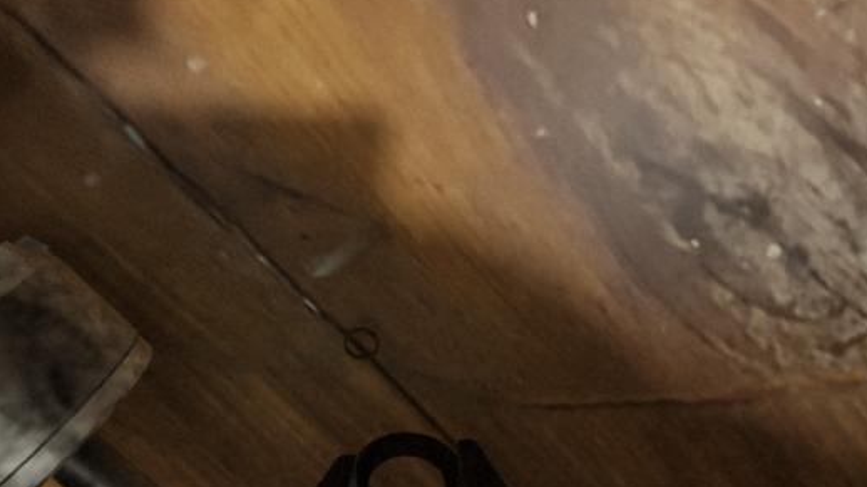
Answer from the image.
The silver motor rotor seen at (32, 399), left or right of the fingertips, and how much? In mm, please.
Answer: 70 mm left
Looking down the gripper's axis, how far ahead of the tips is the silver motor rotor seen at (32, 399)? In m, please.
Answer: ~0.010 m
